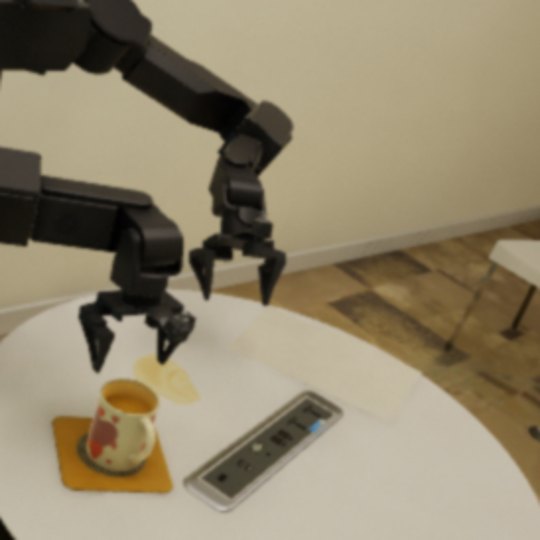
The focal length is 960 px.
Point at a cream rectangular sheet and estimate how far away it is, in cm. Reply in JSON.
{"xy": [351, 373], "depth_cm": 172.5}
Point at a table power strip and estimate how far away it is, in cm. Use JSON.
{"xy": [245, 462], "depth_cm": 140.6}
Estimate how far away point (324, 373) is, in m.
1.70
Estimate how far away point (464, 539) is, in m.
1.40
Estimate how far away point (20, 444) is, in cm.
130.7
